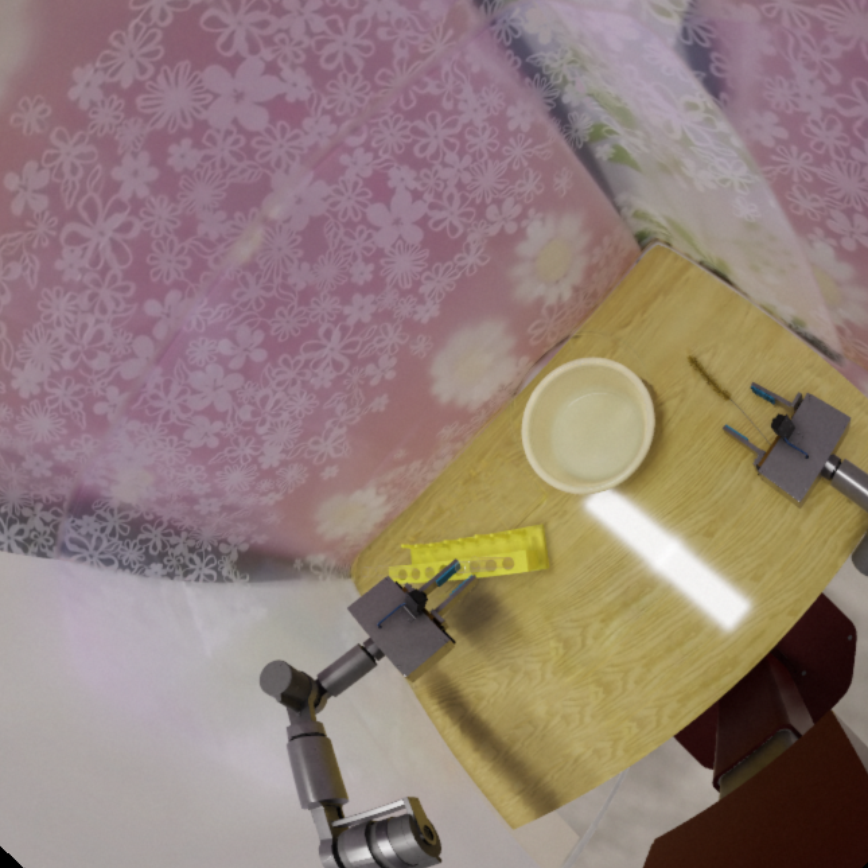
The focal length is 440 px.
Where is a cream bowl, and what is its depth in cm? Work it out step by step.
Pixel: (598, 405)
Edge pixels: (557, 488), (619, 363)
Size in the image = √((619 - 557)² + (488 - 363)²) = 140 px
Actual size ≈ 22.6 cm
Distance = focal length × actual size / size in the image = 440 × 22.6 / 140 = 71.0 cm
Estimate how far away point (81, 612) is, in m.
0.41
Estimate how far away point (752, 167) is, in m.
0.35
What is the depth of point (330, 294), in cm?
52.1
